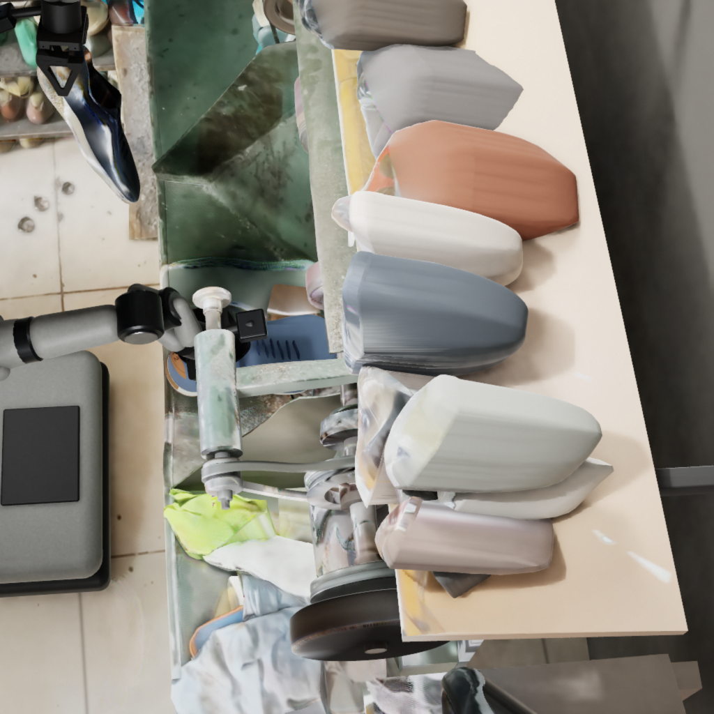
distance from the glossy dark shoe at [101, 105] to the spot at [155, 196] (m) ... 0.91
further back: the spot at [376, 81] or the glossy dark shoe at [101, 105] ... glossy dark shoe at [101, 105]
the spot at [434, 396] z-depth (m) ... 1.34
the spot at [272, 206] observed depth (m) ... 2.23
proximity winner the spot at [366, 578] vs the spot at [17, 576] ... spot at [366, 578]
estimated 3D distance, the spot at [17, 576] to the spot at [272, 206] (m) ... 0.88
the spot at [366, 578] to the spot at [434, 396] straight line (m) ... 0.25
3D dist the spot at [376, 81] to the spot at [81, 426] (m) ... 1.24
